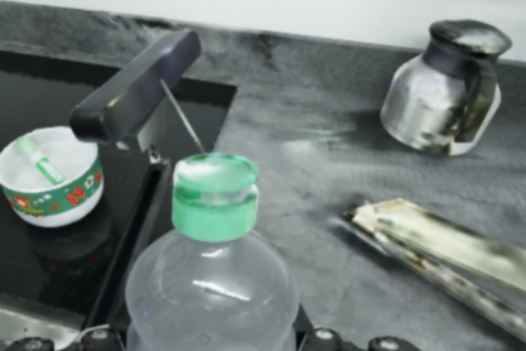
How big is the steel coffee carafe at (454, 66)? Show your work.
Physical span ≈ 21.3 cm
Edges: (424, 151), (471, 20)
Span in pixels = sqrt((471 - 424)^2 + (151 - 20)^2) = 139 px
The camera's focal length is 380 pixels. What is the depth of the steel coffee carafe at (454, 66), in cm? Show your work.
Distance from the camera = focal length * physical span / span in pixels = 380 * 21.3 / 139 = 58.2 cm
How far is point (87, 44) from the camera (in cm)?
87.2
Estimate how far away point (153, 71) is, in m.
0.33
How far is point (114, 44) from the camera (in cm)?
85.4
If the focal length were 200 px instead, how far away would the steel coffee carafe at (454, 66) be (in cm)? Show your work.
Distance from the camera = focal length * physical span / span in pixels = 200 * 21.3 / 139 = 30.6 cm
